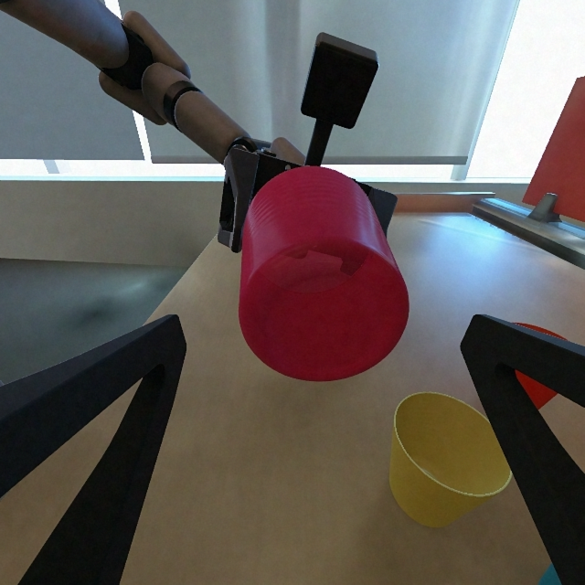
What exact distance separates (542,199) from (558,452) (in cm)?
100.7

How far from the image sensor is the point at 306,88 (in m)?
0.181

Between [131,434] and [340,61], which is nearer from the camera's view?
[131,434]

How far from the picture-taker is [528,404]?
0.225 feet

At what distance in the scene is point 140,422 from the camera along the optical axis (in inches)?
2.61

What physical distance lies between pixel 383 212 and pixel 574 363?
0.454ft

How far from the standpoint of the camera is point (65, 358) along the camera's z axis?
140.2cm

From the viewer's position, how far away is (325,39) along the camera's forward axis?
6.45 inches

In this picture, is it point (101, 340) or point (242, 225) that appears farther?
point (101, 340)

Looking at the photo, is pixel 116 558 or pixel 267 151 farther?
pixel 267 151

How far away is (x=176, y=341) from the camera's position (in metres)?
0.080

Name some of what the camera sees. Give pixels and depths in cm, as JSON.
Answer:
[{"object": "yellow plastic cup", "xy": [449, 435], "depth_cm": 23.9}, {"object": "pink plastic cup", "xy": [313, 269], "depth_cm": 7.4}]

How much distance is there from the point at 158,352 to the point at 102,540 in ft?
0.123

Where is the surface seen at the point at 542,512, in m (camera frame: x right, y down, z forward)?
(0.056, 0.049, 0.061)

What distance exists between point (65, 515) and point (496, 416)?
10.4cm

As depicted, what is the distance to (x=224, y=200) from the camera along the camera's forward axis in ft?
0.637

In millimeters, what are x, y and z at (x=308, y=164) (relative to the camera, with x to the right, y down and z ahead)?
(13, -106, 222)

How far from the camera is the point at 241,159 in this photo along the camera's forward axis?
171mm
